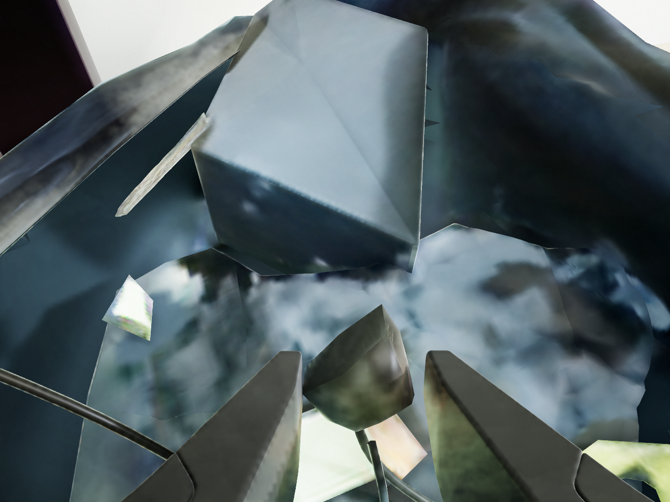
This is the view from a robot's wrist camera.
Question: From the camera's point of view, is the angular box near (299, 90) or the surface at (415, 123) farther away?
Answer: the angular box near (299, 90)

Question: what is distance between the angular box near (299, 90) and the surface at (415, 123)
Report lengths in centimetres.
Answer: About 4.7 cm.

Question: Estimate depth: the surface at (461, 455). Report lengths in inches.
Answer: Roughly 2.8 in.

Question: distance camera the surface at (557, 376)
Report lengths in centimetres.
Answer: Somewhere near 13.2 cm.

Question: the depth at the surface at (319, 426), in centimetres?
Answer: Close to 12.1 cm.

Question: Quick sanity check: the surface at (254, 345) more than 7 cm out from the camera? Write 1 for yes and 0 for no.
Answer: 1

